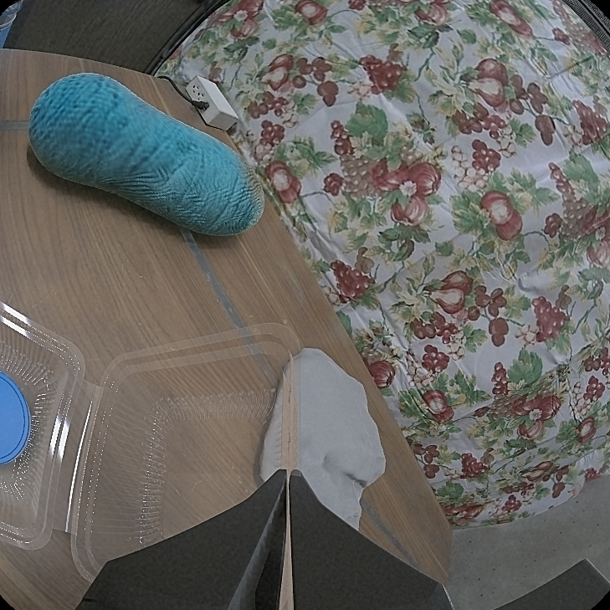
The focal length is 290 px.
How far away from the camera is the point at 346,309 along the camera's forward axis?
597 mm

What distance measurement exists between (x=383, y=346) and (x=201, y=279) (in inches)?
16.31

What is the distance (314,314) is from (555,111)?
619 millimetres

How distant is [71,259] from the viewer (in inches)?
8.00

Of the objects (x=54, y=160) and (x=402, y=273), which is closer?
(x=54, y=160)

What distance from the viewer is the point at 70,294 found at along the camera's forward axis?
0.194 metres

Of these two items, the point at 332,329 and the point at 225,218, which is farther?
the point at 332,329

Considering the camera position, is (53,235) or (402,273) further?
(402,273)

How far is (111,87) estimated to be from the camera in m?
0.175

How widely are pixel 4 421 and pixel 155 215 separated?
0.918 ft

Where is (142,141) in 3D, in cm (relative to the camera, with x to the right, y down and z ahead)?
(-15.4, -15.5, 21.3)

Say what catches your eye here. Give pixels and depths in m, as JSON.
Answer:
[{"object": "white power outlet box", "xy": [207, 96], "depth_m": 0.476}, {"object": "blue yarn", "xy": [123, 142], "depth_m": 0.200}]

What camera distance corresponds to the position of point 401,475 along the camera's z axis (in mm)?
526

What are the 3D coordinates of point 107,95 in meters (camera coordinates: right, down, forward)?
(-0.180, -0.192, 0.170)

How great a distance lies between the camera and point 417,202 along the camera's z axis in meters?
0.465

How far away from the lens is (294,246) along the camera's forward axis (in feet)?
1.884

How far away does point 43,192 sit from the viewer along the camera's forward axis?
0.189 metres

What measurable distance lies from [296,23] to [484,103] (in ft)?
1.442
